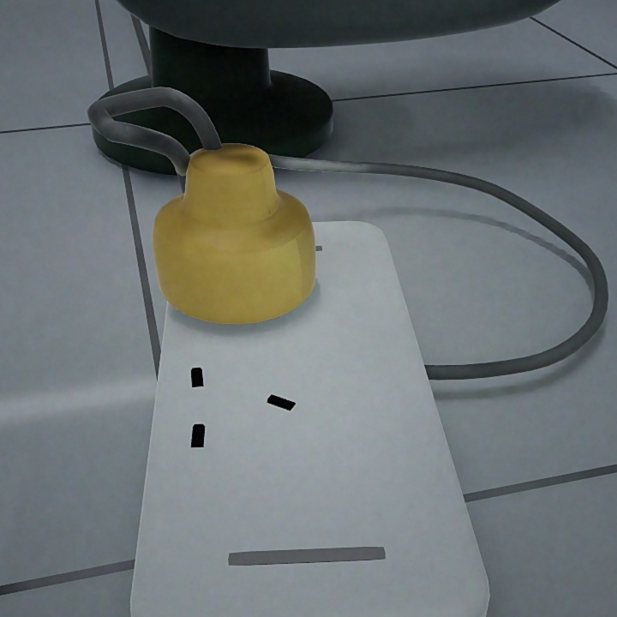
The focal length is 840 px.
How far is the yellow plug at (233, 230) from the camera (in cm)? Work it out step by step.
True size ≈ 4.7 cm
Opposite edges: (233, 143), (233, 323)
Apparent size = 323 - 143 = 180 px
Distance = focal length * true size / apparent size = 840 * 4.7 / 180 = 21.9 cm
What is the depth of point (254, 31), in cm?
34.7
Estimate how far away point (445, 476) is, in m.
0.180
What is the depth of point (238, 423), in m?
0.194
